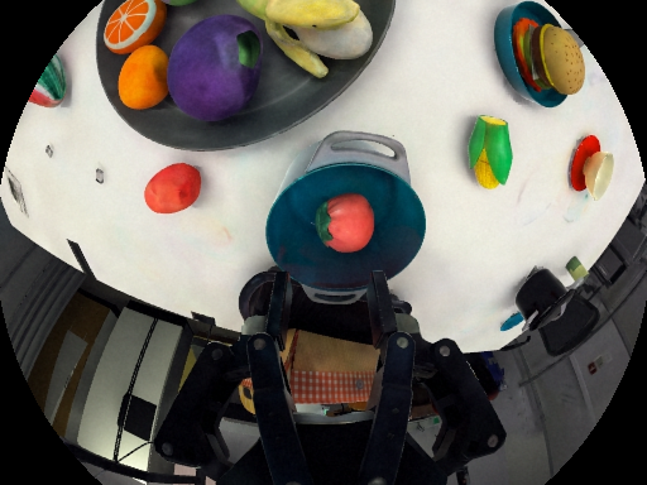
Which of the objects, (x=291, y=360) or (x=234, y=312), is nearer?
(x=291, y=360)

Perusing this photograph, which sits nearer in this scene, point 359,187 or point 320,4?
point 320,4

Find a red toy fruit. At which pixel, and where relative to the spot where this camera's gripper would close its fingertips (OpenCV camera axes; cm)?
(354, 217), offset (2.2, -4.1, 5.9)

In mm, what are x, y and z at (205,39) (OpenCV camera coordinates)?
(-70, -120, 82)

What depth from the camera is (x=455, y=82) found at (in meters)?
0.143

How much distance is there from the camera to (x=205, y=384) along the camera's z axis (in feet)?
0.219

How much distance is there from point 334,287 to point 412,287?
18.2 centimetres

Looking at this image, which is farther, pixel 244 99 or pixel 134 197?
pixel 134 197

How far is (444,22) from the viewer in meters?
0.106

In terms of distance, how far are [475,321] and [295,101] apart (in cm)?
54.5

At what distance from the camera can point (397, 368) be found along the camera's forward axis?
0.074 m

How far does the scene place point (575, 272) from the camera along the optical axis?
0.280 meters

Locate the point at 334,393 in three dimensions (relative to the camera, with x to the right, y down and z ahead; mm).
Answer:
(14, 199, 253)

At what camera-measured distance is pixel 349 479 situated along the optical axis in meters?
0.044

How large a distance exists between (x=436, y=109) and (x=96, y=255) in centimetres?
57.4

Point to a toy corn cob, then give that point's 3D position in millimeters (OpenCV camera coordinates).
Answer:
[489, 134], at (144, -94, 143)

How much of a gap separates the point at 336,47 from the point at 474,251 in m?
0.304

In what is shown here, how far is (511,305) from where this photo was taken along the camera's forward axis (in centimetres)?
39.0

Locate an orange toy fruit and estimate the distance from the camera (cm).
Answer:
(152,85), 10.7 cm

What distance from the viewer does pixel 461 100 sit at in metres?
0.153

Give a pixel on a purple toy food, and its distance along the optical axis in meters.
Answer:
(204,68), 0.093 meters
